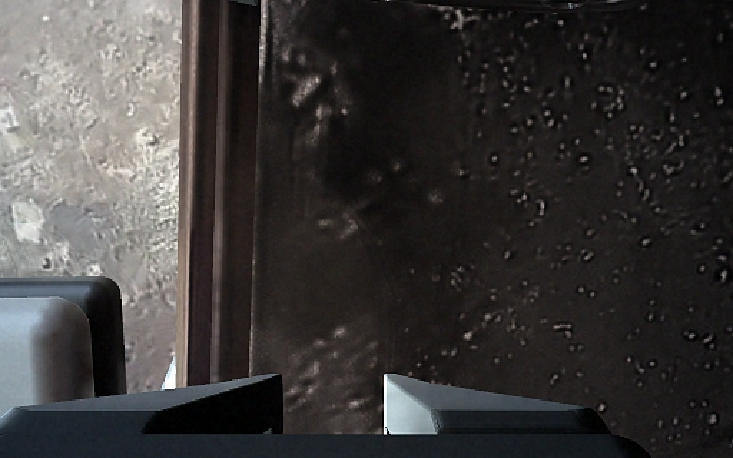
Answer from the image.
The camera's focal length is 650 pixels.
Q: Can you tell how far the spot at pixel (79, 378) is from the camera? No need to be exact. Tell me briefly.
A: Looks like 27 inches.
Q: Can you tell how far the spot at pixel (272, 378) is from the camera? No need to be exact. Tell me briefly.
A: Looks like 5 inches.
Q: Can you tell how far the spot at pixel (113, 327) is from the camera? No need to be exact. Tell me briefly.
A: Looks like 30 inches.
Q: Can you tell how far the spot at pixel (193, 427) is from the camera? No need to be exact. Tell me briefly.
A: Looks like 3 inches.
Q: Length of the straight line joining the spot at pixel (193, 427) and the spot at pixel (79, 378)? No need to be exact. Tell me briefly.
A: 27 inches or so.
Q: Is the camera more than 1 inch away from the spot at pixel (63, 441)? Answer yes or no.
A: Yes.
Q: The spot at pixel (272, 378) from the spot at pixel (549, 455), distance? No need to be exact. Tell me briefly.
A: About 3 inches, straight-line.
